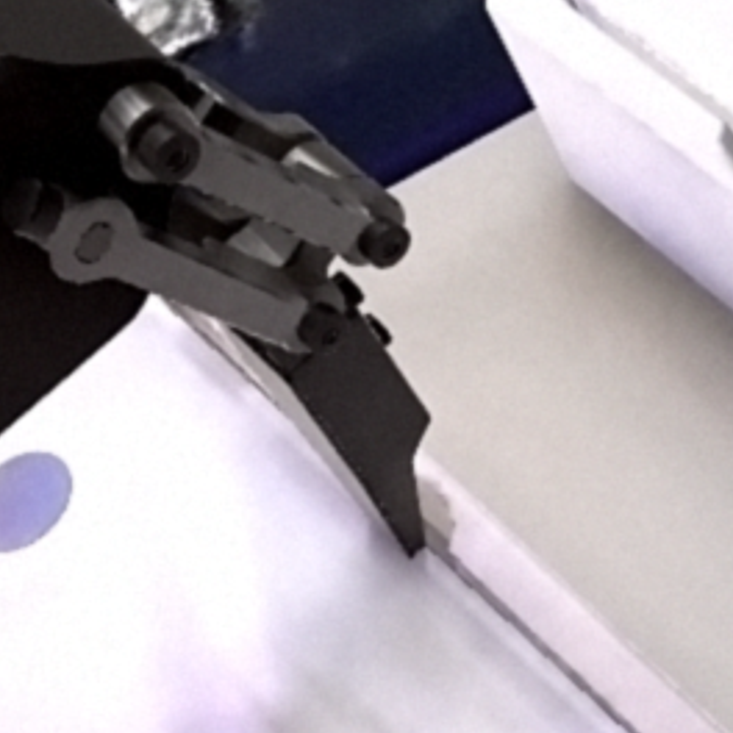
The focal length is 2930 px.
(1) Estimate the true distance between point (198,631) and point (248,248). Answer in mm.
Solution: Approximately 75mm.
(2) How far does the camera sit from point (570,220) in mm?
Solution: About 505mm.
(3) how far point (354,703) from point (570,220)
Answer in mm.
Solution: About 131mm.
